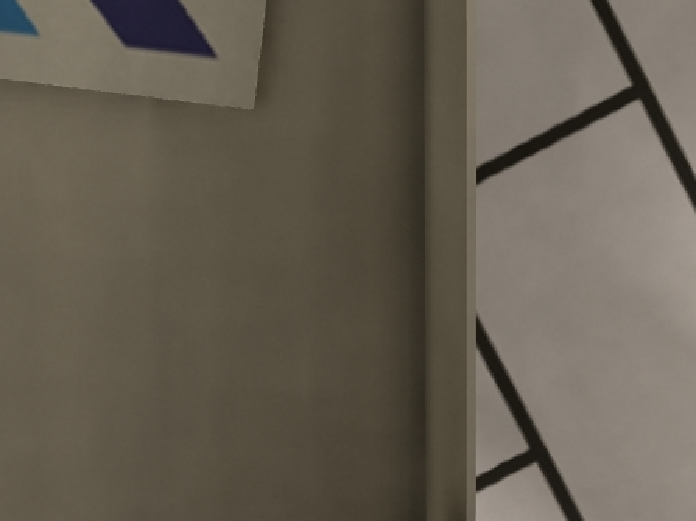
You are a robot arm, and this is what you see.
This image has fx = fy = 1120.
- Estimate depth: the spot at (x=78, y=17). (Unit: cm) Number only.
= 13.0
- Please report the distance between the lens and the spot at (x=237, y=439). (Unit: cm) Number only.
= 13.3
- Measure the straight-line distance from the spot at (x=338, y=416) to the spot at (x=561, y=47). (Unit: cm) Number only.
= 18.6
- Say the depth of the spot at (x=523, y=103). (Unit: cm) Number only.
= 29.5
- What's the distance between the spot at (x=109, y=263) and the spot at (x=651, y=364), in cm? Number only.
= 20.0
